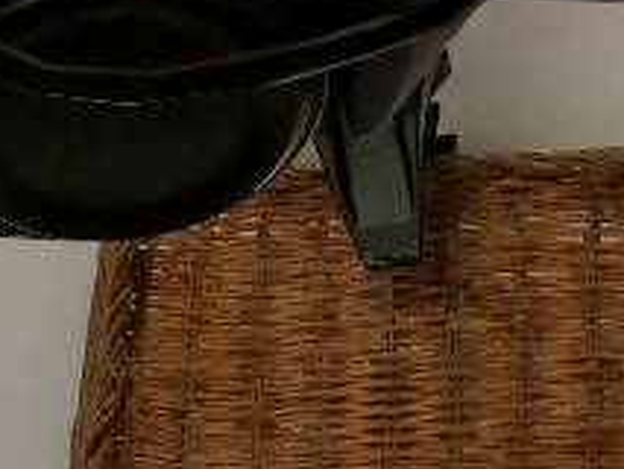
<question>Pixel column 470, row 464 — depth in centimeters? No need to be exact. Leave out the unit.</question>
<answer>48</answer>
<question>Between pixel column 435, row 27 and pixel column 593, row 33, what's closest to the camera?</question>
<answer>pixel column 435, row 27</answer>
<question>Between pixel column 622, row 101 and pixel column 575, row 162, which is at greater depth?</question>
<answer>pixel column 622, row 101</answer>
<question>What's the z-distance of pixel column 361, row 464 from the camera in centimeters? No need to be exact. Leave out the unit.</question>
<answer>49</answer>
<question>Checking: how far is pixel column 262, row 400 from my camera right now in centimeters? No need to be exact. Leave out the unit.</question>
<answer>50</answer>
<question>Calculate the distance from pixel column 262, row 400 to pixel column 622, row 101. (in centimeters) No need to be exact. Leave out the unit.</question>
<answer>27</answer>
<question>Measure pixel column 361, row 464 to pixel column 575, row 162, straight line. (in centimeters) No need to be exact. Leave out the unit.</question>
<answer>14</answer>
